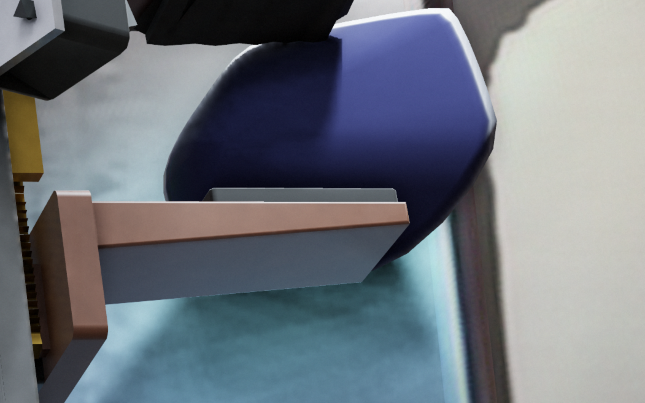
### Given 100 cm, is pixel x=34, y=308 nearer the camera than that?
yep

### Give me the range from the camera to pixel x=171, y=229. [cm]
49.5 cm

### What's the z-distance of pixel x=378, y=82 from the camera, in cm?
54.0 cm

